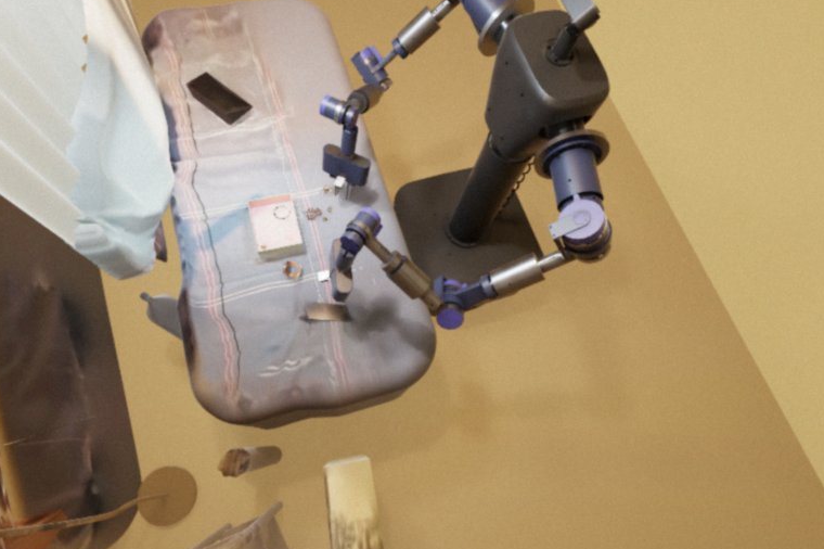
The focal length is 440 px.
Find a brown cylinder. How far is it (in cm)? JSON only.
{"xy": [237, 459], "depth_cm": 132.3}
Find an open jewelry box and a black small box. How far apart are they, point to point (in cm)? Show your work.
Open jewelry box: at (286, 232), depth ≈ 153.2 cm
Black small box: at (204, 93), depth ≈ 161.0 cm
Offset across the image ≈ 61.2 cm
Depth offset = 161.0 − 153.2 = 7.8 cm
Straight-line distance = √(offset across the image² + depth offset²) = √(61.2² + 7.8²) = 61.7 cm
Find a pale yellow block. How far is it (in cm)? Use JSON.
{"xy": [349, 525], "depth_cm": 136.4}
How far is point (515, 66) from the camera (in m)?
1.087
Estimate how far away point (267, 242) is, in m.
1.514
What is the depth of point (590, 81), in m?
1.044
